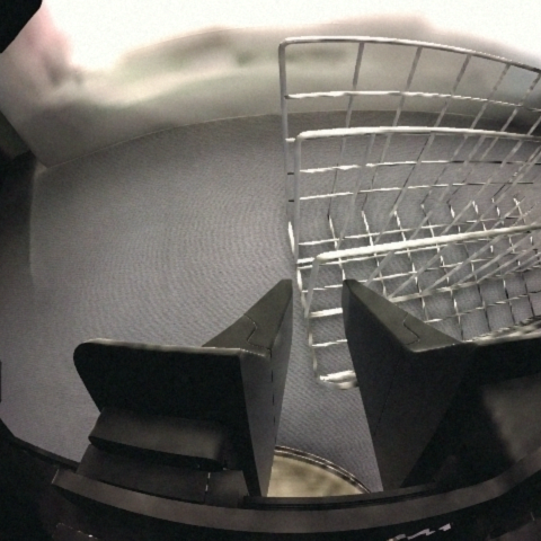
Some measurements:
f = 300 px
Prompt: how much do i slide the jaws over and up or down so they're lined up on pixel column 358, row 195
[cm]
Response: 5 centimeters to the right; 1 centimeter up

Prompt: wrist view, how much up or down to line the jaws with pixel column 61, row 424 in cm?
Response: 14 centimeters down

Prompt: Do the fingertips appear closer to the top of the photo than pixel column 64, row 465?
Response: yes

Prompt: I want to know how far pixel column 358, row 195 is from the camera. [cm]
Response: 25 centimeters

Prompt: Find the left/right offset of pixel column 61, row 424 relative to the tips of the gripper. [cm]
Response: 20 centimeters to the left

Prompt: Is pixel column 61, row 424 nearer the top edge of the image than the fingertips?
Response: no

